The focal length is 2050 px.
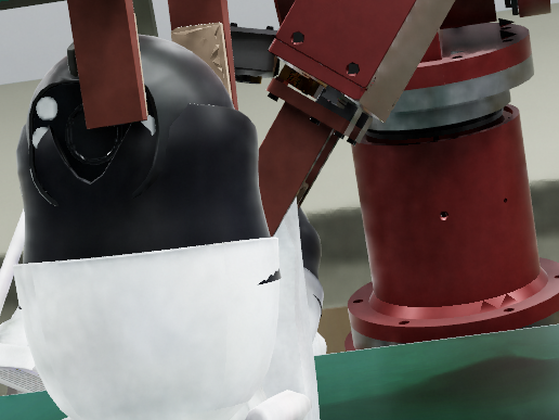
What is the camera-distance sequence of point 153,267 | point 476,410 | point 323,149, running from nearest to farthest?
point 153,267 → point 323,149 → point 476,410

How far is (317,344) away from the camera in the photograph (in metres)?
1.696

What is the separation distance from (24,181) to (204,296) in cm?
8.8

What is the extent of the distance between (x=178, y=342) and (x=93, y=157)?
76 mm

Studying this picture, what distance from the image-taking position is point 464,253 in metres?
1.175

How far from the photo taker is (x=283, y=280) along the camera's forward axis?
884 millimetres

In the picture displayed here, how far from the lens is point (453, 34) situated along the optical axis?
121.9cm

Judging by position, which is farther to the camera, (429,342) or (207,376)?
(429,342)

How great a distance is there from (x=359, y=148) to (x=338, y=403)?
0.182 m

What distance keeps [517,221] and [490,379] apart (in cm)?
14.7

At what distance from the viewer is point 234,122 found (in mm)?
770

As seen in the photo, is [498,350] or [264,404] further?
[498,350]

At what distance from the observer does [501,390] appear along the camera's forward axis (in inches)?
41.35

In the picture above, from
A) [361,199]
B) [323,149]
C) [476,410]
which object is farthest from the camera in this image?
[361,199]

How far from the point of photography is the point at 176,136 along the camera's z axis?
754mm

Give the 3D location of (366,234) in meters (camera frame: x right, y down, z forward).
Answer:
(0.052, 0.015, 1.214)

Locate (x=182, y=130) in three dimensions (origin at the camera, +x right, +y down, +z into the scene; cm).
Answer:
(-3.6, -2.9, 75.5)

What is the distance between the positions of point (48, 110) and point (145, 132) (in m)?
0.042

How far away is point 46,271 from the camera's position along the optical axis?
2.475ft

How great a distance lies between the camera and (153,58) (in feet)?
2.506

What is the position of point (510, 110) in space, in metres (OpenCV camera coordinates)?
(0.137, -0.059, 1.212)

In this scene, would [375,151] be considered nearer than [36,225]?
No
